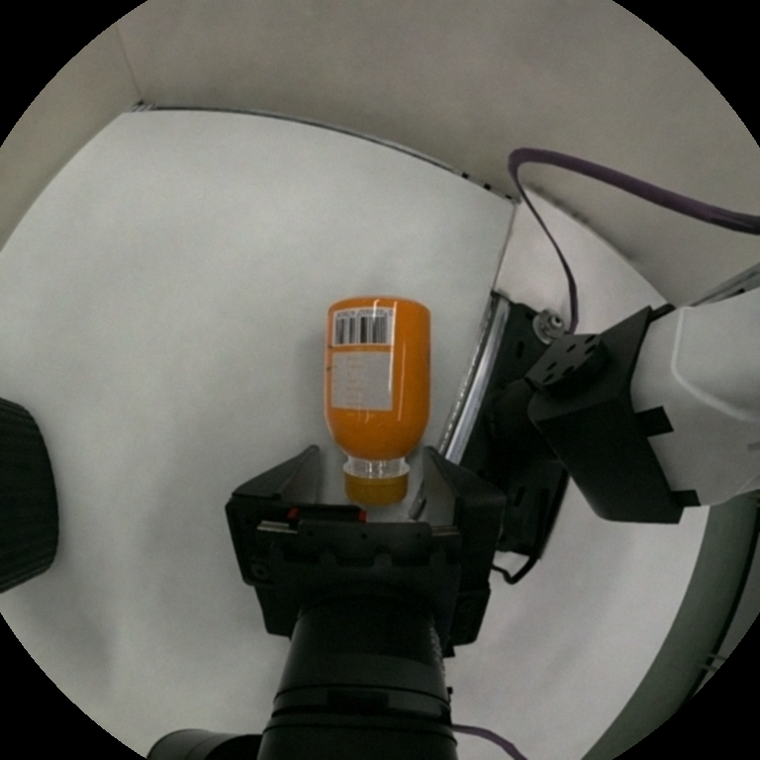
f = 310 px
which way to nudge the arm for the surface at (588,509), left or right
Confirmed: right.
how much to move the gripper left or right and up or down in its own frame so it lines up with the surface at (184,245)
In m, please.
To center the surface at (184,245) on the tool axis, the gripper moves 0.174 m left and 0.177 m up.
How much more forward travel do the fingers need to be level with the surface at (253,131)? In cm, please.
Looks like 10.9 cm.
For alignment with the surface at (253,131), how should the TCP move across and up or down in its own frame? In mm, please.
The alignment correction needed for the surface at (253,131) in the gripper's frame is 150 mm left and 355 mm up.
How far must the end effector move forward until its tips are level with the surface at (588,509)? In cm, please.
About 2.0 cm along the axis.
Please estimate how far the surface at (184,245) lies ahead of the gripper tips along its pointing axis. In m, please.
Around 0.045 m forward.
